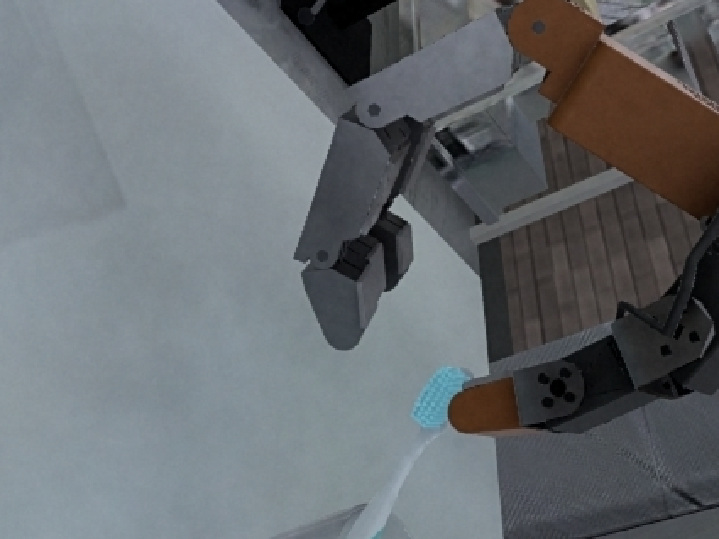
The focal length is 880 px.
> is pixel (38, 467) behind pixel (144, 110) depth-wise
(A) No
(B) Yes
(A)
> Depth estimate for pixel (166, 504), please.
(A) 1671 mm
(B) 407 mm
(C) 201 mm
(D) 825 mm
(B)
> Say which is more distant from the camera: pixel (638, 374) or pixel (66, 401).
(A) pixel (638, 374)
(B) pixel (66, 401)
(B)
> Depth of pixel (186, 494) from the viewer?
(A) 419 mm
(B) 261 mm
(A)
> how far apart pixel (38, 467) and pixel (115, 218)
(A) 74 mm
(B) 133 mm
(B)
> Distance of pixel (115, 218) from the lens?
(A) 443 mm
(B) 684 mm
(C) 1055 mm
(A)
